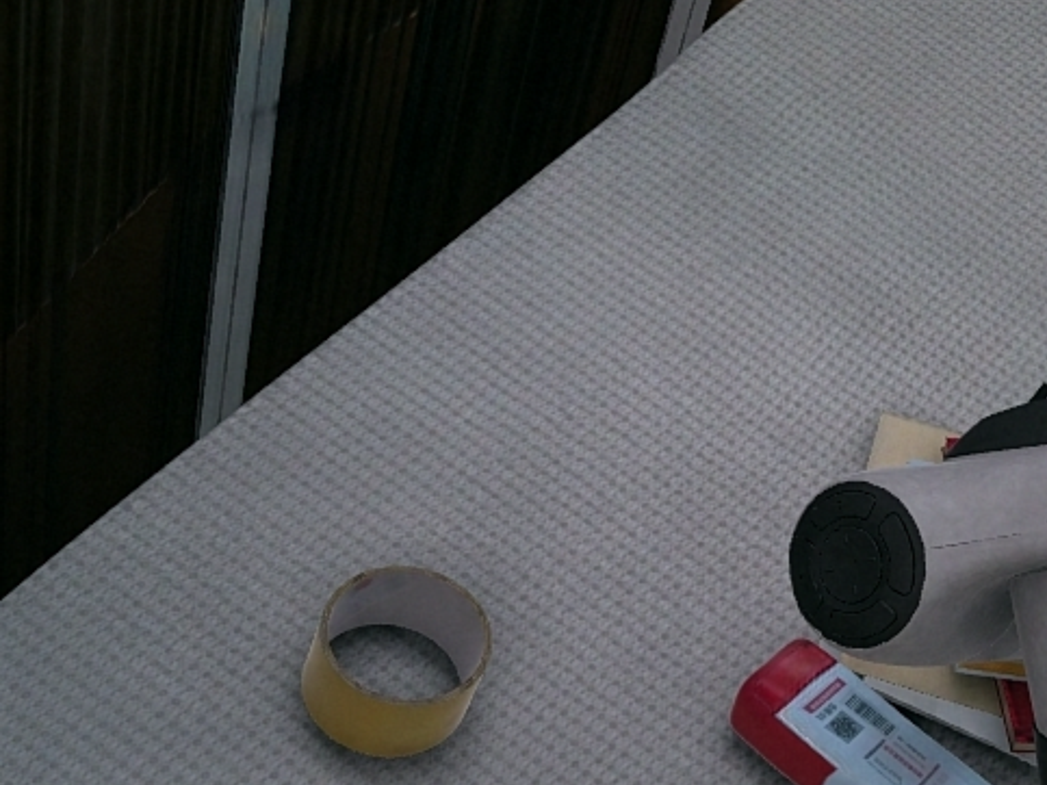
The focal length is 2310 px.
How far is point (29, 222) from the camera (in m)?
1.31
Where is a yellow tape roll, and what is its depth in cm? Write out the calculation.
Position in the image: (436, 612)
Opposite edges: (357, 750), (433, 572)
Span in the image = sqrt((433 - 357)^2 + (750 - 572)^2) = 194 px
Real span: about 9.5 cm
Distance = focal length * real span / span in the image = 2310 * 9.5 / 194 = 113.1 cm
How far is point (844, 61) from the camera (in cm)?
159.7
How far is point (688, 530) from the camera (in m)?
1.28
